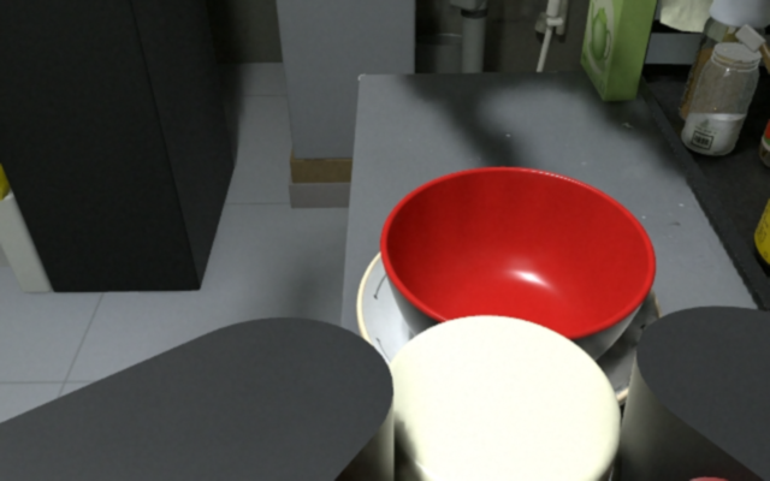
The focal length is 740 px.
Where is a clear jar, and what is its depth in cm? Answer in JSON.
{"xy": [724, 95], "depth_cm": 60.6}
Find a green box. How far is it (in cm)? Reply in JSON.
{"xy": [617, 70], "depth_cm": 73.1}
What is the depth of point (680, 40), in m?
1.18
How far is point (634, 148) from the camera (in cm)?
68.4
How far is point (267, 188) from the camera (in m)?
2.04
